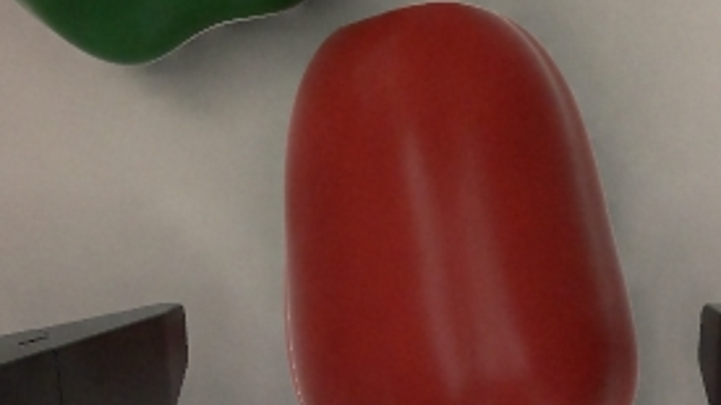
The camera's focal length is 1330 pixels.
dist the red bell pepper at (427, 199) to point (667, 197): 70 millimetres
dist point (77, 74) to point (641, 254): 115 millimetres
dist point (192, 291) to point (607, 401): 98 millimetres
